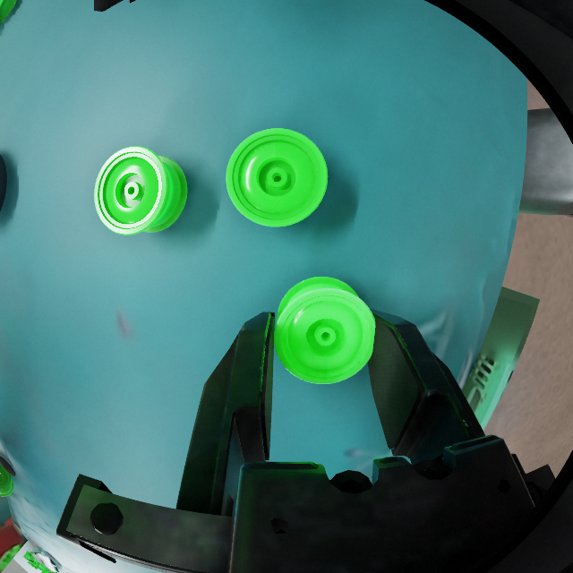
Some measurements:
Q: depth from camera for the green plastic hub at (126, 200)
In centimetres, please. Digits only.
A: 9.9
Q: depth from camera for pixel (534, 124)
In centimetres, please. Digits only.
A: 15.2
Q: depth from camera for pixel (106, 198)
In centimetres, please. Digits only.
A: 9.7
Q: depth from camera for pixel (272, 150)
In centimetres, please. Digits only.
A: 9.1
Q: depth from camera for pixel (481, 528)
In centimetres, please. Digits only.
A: 1.8
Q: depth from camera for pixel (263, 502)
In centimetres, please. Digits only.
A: 2.4
